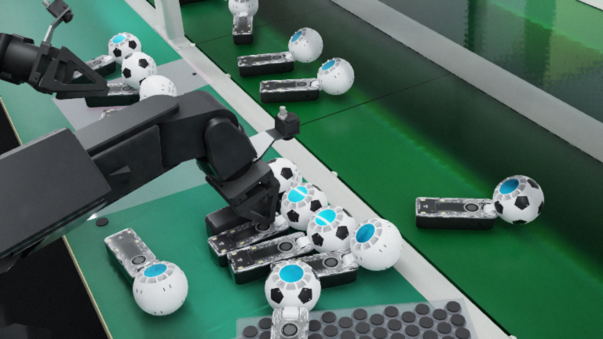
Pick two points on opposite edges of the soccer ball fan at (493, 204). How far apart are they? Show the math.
True size ≈ 17.0 cm
Edge pixels: (415, 220), (543, 195)
Size in pixels = √((543 − 415)² + (220 − 195)²) = 130 px
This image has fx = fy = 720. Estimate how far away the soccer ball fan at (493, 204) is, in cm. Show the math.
Depth = focal length × true size ÷ size in pixels = 720 × 17.0 ÷ 130 = 94.2 cm
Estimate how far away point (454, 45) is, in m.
1.453
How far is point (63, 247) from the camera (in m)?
2.184
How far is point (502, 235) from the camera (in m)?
0.982
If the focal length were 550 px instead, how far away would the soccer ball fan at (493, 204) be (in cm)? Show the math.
Depth = focal length × true size ÷ size in pixels = 550 × 17.0 ÷ 130 = 71.9 cm
